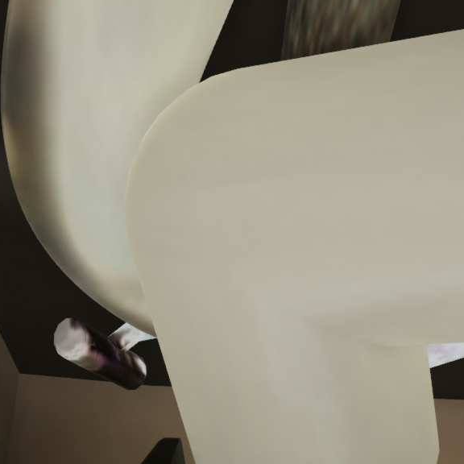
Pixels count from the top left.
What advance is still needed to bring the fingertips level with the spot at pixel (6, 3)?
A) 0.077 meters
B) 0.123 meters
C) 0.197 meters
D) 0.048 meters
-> D) 0.048 meters
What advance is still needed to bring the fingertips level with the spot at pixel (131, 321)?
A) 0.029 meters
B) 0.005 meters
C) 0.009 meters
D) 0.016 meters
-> A) 0.029 meters
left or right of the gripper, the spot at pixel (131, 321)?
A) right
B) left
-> B) left
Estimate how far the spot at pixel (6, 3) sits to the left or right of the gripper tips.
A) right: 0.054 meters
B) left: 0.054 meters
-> B) left: 0.054 meters
